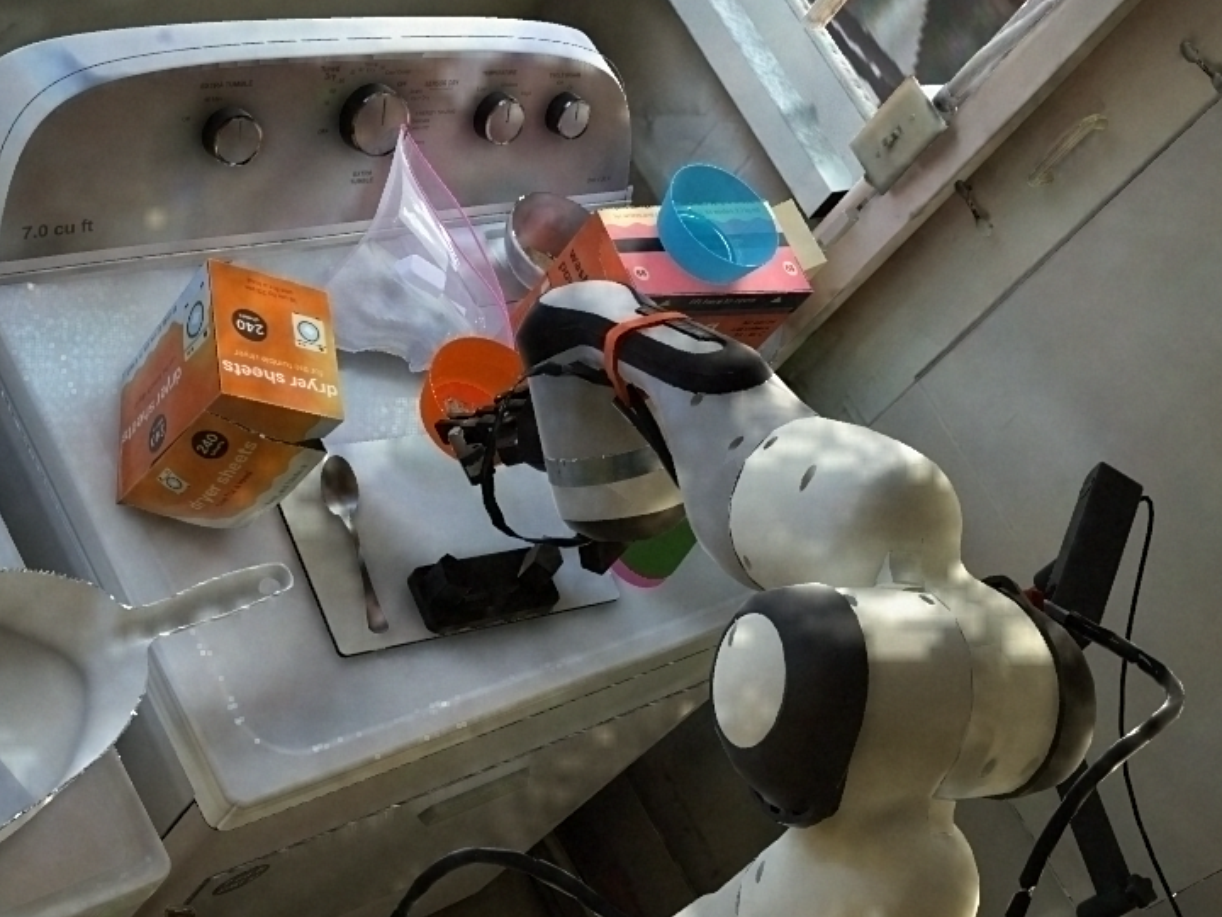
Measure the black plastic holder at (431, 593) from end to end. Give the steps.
True size: about 13.1 cm
Endpoints: (414, 600), (558, 569)
Size in pixels = sqrt((558 - 414)^2 + (600 - 569)^2) = 147 px
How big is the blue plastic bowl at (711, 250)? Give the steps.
True size: about 11.9 cm
Endpoints: (670, 182), (756, 268)
Size in pixels = sqrt((756 - 670)^2 + (268 - 182)^2) = 122 px
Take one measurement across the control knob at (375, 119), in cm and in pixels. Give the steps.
True size: about 6.5 cm
Endpoints: (359, 152), (390, 90)
Size in pixels = sqrt((390 - 359)^2 + (152 - 90)^2) = 69 px
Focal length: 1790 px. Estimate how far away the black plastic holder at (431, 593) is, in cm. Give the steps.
Depth = focal length * true size / size in pixels = 1790 * 13.1 / 147 = 159.5 cm
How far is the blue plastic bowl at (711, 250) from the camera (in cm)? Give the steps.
Depth = focal length * true size / size in pixels = 1790 * 11.9 / 122 = 174.6 cm
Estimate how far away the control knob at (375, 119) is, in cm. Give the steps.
Depth = focal length * true size / size in pixels = 1790 * 6.5 / 69 = 168.6 cm
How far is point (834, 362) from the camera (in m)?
2.05
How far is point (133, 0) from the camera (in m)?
1.81
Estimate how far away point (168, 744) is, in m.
1.42
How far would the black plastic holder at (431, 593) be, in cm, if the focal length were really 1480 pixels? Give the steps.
Depth = focal length * true size / size in pixels = 1480 * 13.1 / 147 = 131.9 cm
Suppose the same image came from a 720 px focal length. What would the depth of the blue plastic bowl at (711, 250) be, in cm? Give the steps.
Depth = focal length * true size / size in pixels = 720 * 11.9 / 122 = 70.2 cm
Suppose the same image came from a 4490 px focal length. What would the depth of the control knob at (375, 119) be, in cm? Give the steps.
Depth = focal length * true size / size in pixels = 4490 * 6.5 / 69 = 423.0 cm
